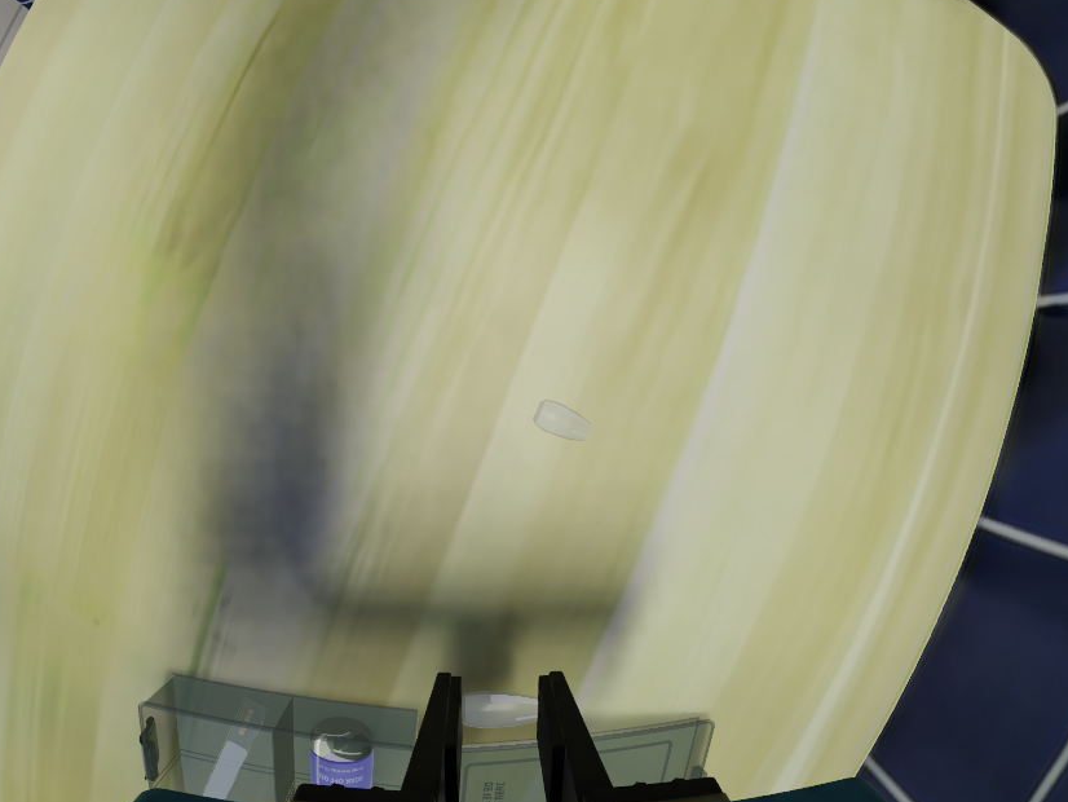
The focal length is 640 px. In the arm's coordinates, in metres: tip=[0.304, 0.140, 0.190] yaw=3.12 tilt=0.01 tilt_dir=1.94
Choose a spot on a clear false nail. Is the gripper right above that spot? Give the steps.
Clear false nail: pixel (576, 423)
Where the gripper would land: (493, 599)
Offset right in the picture ≈ 0.034 m
Offset up in the picture ≈ 0.078 m
Picture right, in the arm's axes = (cos(yaw), sin(yaw)) = (cos(3.12), sin(3.12)) = (-1.000, 0.022)
Picture up, in the arm's axes = (-sin(yaw), cos(yaw)) = (-0.022, -1.000)
Move = offset right * picture right + offset up * picture up = 0.034 * (-1.000, 0.022) + 0.078 * (-0.022, -1.000) = (-0.036, -0.077) m
New position = tip + move = (0.304, 0.140) + (-0.036, -0.077) = (0.268, 0.063) m
Length of the move = sqrt((-0.036)^2 + (-0.077)^2) = 0.085 m
Lined up (within 0.02 m)? 0.085 >= 0.02, so no
